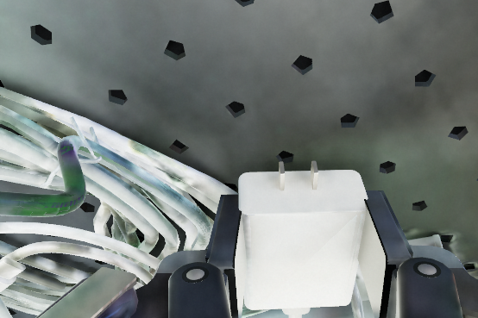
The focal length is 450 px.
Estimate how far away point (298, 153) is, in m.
0.15
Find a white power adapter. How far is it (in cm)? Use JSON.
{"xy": [316, 246], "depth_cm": 13.7}
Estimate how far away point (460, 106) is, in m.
0.14
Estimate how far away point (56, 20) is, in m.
0.12
